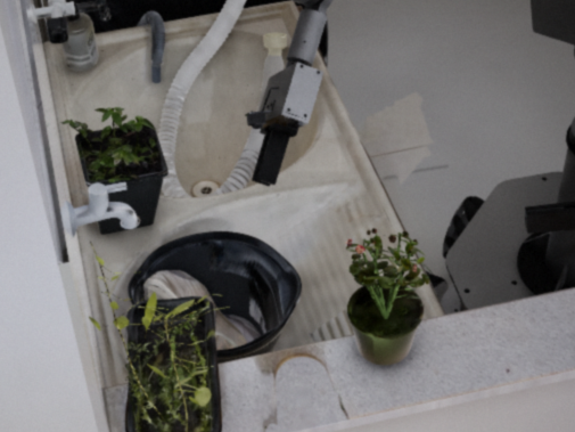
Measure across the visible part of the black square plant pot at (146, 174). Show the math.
Real span ≈ 23.0 cm
Edge pixels: (101, 108), (148, 225)
Apparent span = √((148 - 101)² + (225 - 108)²) = 126 px
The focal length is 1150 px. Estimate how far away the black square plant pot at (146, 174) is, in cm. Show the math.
Depth = focal length · real span / apparent span = 1150 · 23.0 / 126 = 209.9 cm
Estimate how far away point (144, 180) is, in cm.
195.5
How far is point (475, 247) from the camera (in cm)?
265.8
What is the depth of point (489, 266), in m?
2.62
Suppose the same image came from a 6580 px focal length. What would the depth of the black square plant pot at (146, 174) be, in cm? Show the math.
Depth = focal length · real span / apparent span = 6580 · 23.0 / 126 = 1201.1 cm
